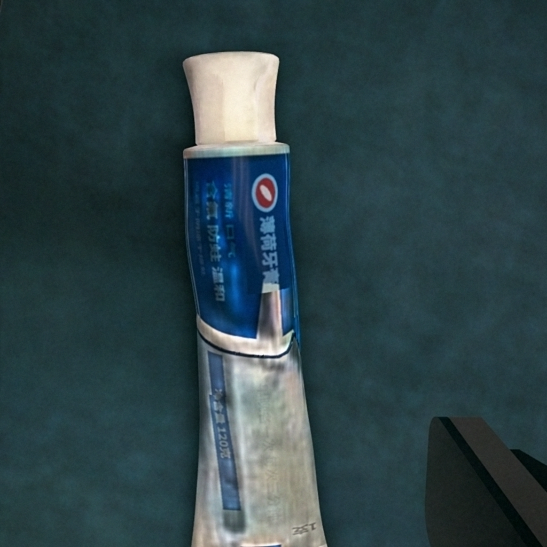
Of the two, the surface at column 476, row 525 and the surface at column 209, row 165, which is closest to the camera?
[A] the surface at column 209, row 165 [B] the surface at column 476, row 525
Answer:
[B] the surface at column 476, row 525
100mm — is the surface at column 321, row 505 closer than that to the camera?
[A] No [B] Yes
Answer:
[A] No
Would you say the surface at column 246, row 485 lies more than 100mm from where the camera is?
[A] No [B] Yes
Answer:
[B] Yes
Along the viewing direction, how far away is the surface at column 63, row 312?
[A] 216mm [B] 442mm
Answer:
[A] 216mm
Judging from the image, how far is the surface at column 476, row 525 from the surface at column 291, row 307?
[A] 228mm [B] 126mm
Answer:
[B] 126mm
Which of the surface at column 328, row 508 and the surface at column 291, row 307 is at the greater distance from the camera?
[A] the surface at column 291, row 307 [B] the surface at column 328, row 508
Answer:
[B] the surface at column 328, row 508
What's the as-the-crow-flies distance from the surface at column 63, row 312 to the surface at column 328, row 508?
[A] 137mm [B] 96mm
Answer:
[A] 137mm
